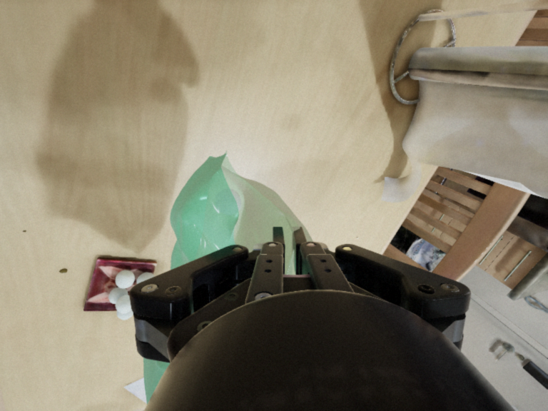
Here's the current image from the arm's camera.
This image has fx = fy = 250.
tool tip to the paper towel holder at pixel <504, 8> along axis: 12.2 cm.
the paper towel holder at pixel <504, 8> L-R distance from jaws: Right: 22.9 cm.
wrist frame vert delta from the gripper's centerline to the paper towel holder at pixel <504, 8>: Up: 21.0 cm.
